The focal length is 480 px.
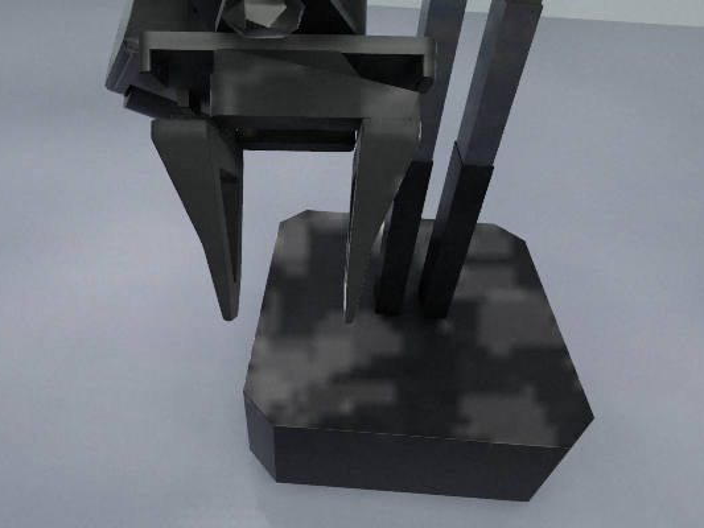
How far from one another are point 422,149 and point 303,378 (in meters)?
0.437

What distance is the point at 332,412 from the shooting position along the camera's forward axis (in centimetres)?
80.7

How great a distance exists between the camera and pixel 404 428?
0.798 meters

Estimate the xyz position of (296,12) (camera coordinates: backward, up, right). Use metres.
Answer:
(-0.105, 0.055, -0.012)

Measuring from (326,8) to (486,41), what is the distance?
0.618 meters

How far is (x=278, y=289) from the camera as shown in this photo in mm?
1009

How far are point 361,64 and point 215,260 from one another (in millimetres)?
88

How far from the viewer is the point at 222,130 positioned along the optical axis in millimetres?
181

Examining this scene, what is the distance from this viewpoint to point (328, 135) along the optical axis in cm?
20.7

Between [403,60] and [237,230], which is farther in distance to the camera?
[237,230]

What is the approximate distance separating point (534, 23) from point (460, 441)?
0.619 m

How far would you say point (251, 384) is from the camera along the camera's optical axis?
32.76 inches

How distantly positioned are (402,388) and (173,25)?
68.3cm

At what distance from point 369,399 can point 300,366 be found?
137 millimetres

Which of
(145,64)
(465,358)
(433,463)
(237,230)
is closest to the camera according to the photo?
(145,64)

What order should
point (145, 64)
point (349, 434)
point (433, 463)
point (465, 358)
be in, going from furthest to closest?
point (465, 358)
point (433, 463)
point (349, 434)
point (145, 64)

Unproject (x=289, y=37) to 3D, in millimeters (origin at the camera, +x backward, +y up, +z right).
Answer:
(-159, 75, -21)

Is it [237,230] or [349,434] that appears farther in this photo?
[349,434]

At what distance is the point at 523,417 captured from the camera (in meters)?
0.834

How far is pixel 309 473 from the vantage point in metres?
0.887

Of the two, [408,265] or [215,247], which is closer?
[215,247]

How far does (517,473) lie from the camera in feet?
2.823

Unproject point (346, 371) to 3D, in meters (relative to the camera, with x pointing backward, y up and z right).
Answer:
(-0.871, -0.194, -0.010)
